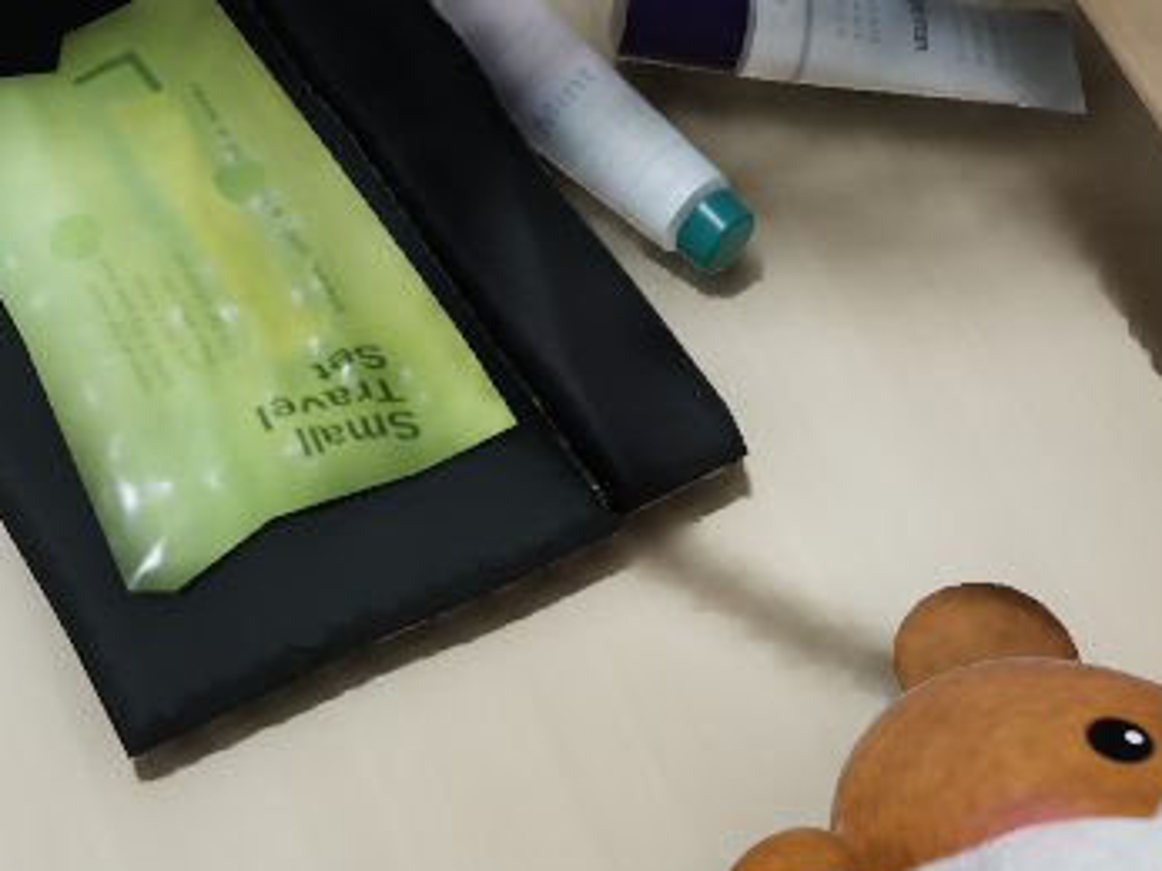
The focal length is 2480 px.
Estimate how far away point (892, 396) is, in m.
0.405
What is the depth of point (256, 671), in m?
0.346
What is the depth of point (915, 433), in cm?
40.2
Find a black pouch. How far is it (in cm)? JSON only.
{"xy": [185, 668], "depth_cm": 34.4}
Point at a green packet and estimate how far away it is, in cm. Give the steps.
Position in the image: (192, 400)
Endpoints: (27, 343), (350, 183)
Apparent size = √((350 − 27)² + (343 − 183)²) = 360 px
Real size ≈ 5.7 cm
Distance = focal length × real size / apparent size = 2480 × 5.7 / 360 = 39.3 cm
